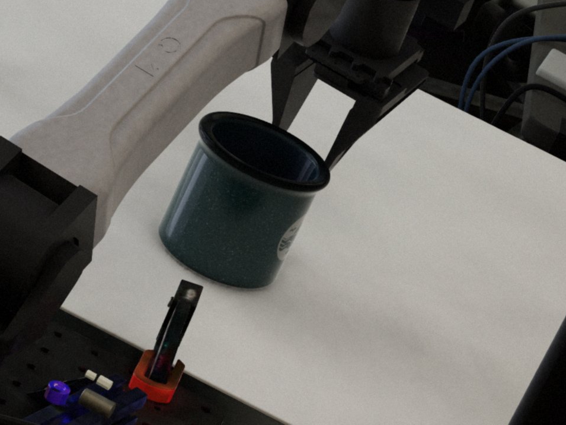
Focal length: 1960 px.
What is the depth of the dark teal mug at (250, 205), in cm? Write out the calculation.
Physical size ≈ 9.5 cm
Opposite edges: (183, 172), (299, 230)
Size in the image = √((299 − 183)² + (230 − 172)²) = 130 px
Depth = focal length × physical size / size in the image = 1960 × 9.5 / 130 = 143.2 cm
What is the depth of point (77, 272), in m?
1.072
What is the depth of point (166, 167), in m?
1.580
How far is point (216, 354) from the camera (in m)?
1.338
